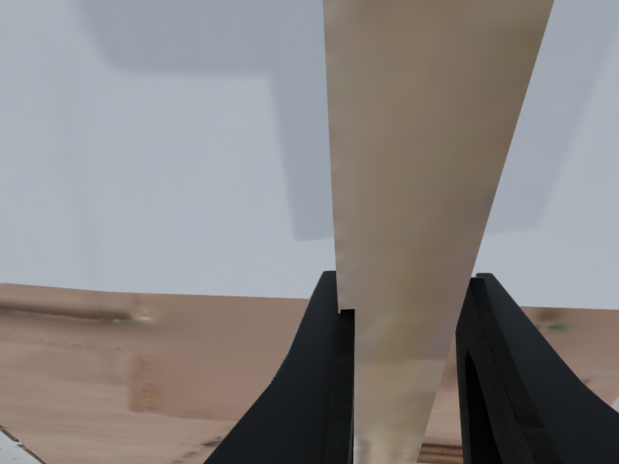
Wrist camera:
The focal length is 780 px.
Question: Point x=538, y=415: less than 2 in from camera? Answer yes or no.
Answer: No.

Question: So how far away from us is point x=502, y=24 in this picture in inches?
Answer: 2.4

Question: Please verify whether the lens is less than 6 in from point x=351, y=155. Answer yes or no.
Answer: Yes.

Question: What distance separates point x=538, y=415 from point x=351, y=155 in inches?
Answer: 1.5

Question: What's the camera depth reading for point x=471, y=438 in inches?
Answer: 4.7

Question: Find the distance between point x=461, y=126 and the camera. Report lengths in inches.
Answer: 2.9

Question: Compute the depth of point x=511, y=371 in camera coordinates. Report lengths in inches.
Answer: 3.8

